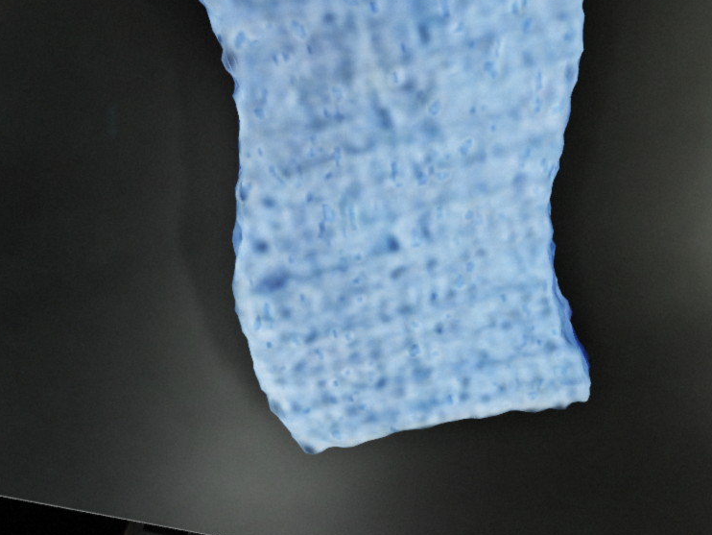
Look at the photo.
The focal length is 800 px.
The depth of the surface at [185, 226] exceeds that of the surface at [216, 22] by 1.3 inches.
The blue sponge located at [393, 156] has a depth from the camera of 5.4 inches.
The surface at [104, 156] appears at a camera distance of 6.1 inches.
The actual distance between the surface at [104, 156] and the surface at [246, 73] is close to 1.6 inches.
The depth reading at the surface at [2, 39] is 5.8 inches.
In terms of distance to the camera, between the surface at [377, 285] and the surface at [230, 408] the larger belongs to the surface at [230, 408].
